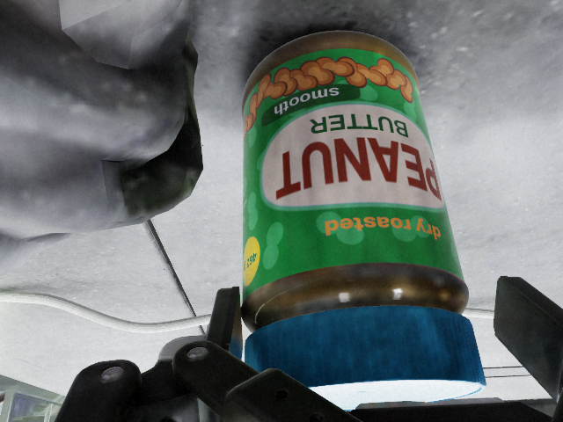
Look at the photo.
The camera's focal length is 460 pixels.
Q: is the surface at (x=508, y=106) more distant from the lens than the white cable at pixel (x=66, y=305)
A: no
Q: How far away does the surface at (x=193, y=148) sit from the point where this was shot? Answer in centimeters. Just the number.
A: 15.9
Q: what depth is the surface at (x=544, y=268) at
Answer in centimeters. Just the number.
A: 41.4
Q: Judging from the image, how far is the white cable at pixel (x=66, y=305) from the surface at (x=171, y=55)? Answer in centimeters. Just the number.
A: 37.7
